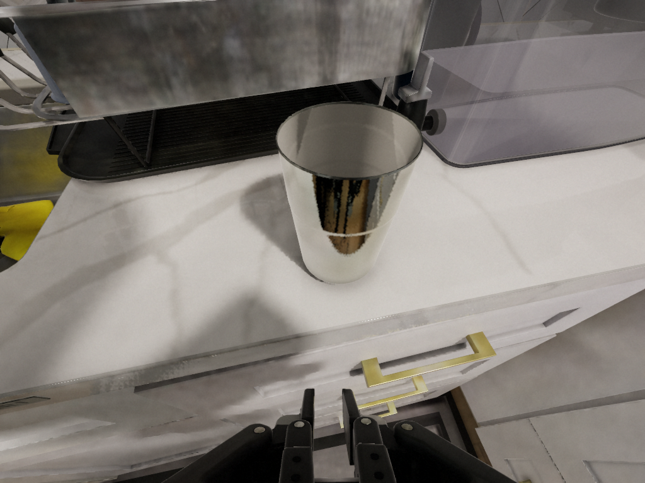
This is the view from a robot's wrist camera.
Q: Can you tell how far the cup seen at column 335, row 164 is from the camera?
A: ~17.3 cm.
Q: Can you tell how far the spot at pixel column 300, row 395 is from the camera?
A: ~33.7 cm.
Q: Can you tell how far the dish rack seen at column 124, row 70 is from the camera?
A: ~18.1 cm.
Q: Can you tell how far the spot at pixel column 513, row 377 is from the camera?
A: ~63.2 cm.
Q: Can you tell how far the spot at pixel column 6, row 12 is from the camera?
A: ~14.8 cm.
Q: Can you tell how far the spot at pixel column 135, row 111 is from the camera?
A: ~20.0 cm.
